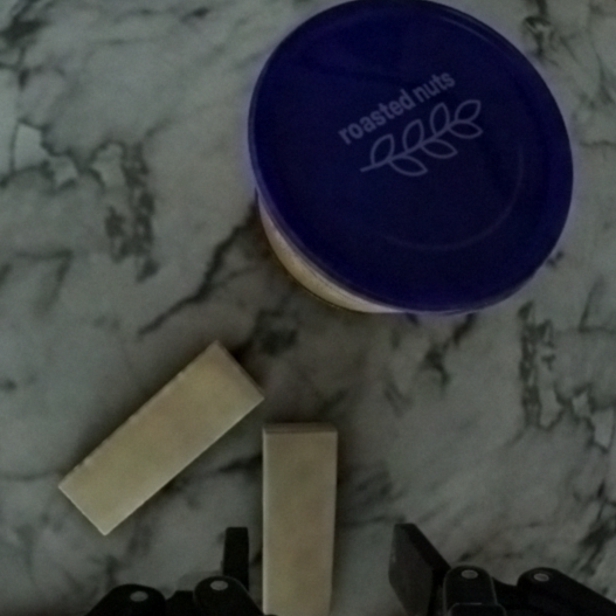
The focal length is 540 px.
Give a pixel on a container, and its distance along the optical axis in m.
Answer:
[427,157], 0.131 m

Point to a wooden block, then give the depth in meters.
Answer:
(300,548), 0.176 meters

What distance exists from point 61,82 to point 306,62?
0.355 ft

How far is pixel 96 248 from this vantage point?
182mm

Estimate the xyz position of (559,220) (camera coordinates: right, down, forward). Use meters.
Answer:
(0.066, -0.025, 0.132)

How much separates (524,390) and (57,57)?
226 mm

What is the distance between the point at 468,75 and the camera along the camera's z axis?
13.4 centimetres

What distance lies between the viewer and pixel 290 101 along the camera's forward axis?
12.9 cm

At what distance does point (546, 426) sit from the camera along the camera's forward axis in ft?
0.68

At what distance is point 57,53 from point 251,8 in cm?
7.7

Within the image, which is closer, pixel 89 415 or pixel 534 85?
pixel 534 85

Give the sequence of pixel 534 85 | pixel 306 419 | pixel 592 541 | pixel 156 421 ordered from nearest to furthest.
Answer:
1. pixel 534 85
2. pixel 156 421
3. pixel 306 419
4. pixel 592 541

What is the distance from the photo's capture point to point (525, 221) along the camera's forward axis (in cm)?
13.4

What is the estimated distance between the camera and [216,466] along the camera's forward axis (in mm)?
187

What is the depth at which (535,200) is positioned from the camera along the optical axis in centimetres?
13.4

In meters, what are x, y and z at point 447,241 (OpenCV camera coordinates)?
(0.034, -0.017, 0.131)

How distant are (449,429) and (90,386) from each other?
5.36 inches

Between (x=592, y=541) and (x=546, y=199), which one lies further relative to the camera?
(x=592, y=541)

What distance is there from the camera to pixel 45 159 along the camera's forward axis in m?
0.18
